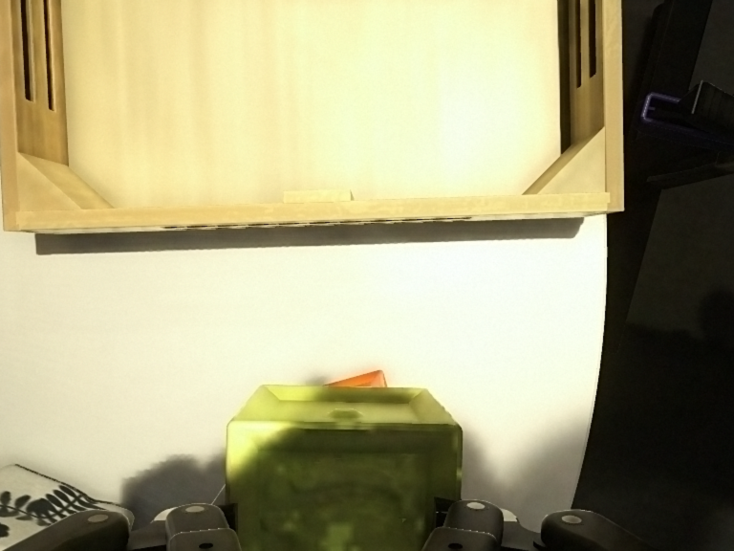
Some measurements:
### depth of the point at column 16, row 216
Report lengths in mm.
286 mm.

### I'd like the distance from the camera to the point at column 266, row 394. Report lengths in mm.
186 mm.

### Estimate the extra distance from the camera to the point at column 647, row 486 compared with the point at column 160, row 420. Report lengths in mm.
731 mm.

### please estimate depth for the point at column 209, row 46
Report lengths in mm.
330 mm.

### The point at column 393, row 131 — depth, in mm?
331 mm.

